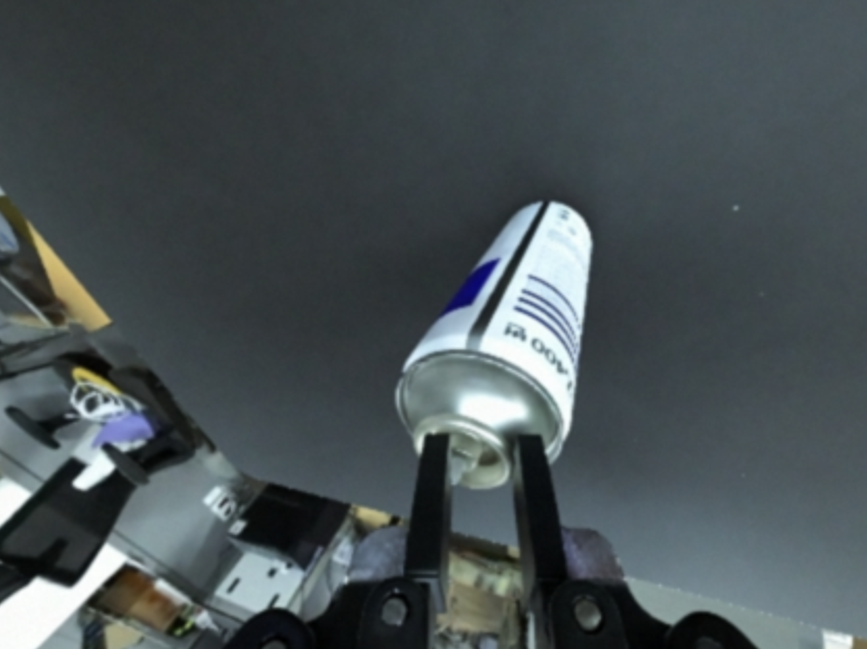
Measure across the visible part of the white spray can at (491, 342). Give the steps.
Physical span ≈ 5.4 cm
Edge pixels: (426, 334), (577, 353)
Span in the image = sqrt((577 - 426)^2 + (353 - 334)^2) = 152 px
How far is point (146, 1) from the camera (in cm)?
22.2
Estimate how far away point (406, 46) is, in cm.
19.6
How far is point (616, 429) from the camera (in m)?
0.321
